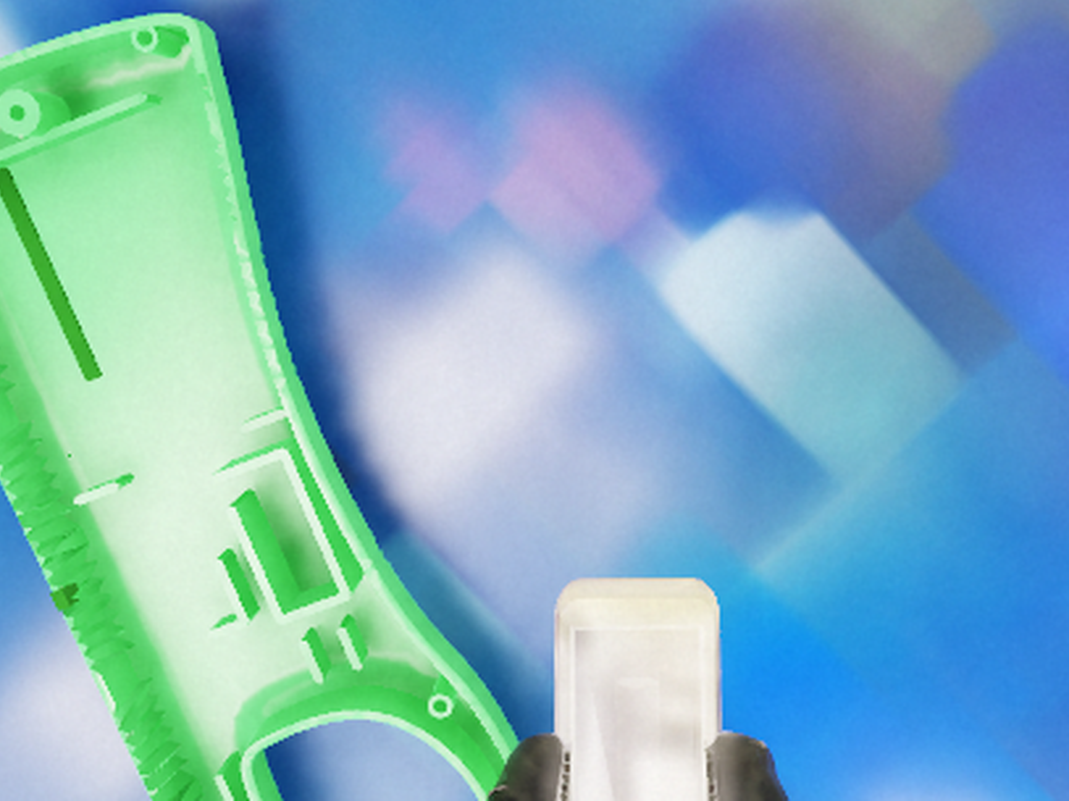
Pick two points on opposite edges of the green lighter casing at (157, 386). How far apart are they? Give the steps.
Real size ≈ 8.6 cm
Endpoints: (14, 52), (305, 729)
Size in the image = √((305 − 14)² + (729 − 52)²) = 737 px
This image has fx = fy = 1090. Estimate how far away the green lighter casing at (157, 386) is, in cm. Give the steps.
Depth = focal length × real size / size in the image = 1090 × 8.6 / 737 = 12.7 cm
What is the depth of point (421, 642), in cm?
12.8
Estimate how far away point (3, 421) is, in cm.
12.9
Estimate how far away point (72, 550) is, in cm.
13.2
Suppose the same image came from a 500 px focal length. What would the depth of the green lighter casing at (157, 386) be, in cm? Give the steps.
Depth = focal length × real size / size in the image = 500 × 8.6 / 737 = 5.8 cm
